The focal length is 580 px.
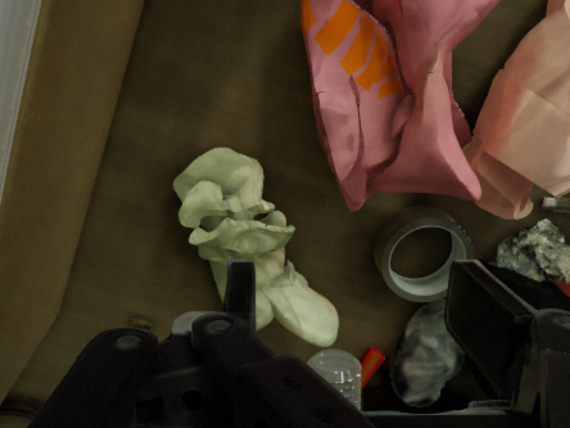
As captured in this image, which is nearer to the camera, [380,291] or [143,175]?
[143,175]

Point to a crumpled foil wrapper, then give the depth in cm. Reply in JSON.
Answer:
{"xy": [557, 270], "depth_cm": 62.6}

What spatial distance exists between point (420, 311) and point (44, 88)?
18.54 inches

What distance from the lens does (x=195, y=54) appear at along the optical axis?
22.02 inches

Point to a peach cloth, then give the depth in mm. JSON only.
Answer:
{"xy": [543, 124], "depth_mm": 502}

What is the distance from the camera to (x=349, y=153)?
1.671ft

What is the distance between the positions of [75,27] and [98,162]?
24.0cm

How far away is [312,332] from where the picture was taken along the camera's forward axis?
21.62 inches

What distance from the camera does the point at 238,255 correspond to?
59.0 cm

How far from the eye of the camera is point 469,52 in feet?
1.883

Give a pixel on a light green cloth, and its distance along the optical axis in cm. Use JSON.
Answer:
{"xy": [218, 192], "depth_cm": 55.2}

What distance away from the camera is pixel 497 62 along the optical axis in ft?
1.899

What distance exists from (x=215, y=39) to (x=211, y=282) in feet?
0.842

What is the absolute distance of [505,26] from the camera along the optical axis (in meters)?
0.568

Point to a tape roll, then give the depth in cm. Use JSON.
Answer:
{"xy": [411, 217], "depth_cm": 59.5}

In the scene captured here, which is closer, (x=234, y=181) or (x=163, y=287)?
(x=234, y=181)

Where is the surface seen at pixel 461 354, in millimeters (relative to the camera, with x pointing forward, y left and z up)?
(637, -191, -152)

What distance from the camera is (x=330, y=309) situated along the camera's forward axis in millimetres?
588

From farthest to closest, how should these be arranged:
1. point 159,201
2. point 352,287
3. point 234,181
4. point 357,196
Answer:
point 352,287
point 159,201
point 234,181
point 357,196

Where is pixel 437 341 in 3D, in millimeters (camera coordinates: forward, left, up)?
(631, -164, -137)

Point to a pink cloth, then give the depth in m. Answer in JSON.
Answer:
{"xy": [353, 28], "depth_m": 0.491}

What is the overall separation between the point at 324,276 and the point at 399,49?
10.40 inches
